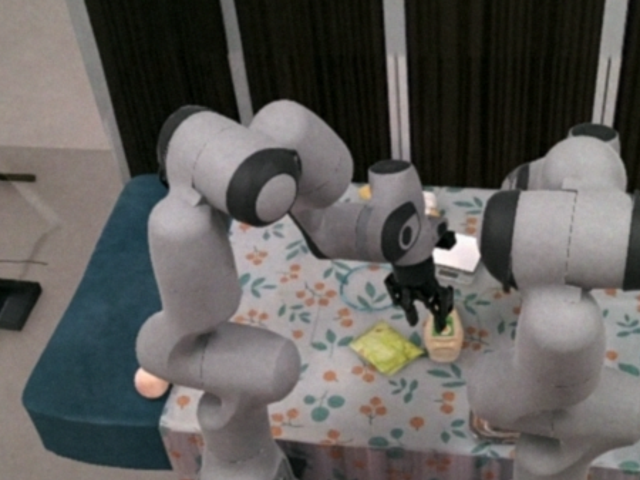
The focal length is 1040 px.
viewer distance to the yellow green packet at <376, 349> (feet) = 6
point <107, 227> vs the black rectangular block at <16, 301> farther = black rectangular block at <16, 301>
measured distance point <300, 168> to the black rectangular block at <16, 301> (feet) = 7
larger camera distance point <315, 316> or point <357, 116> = point <357, 116>
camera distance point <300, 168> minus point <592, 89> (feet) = -3
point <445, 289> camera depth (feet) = 6
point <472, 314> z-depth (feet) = 7
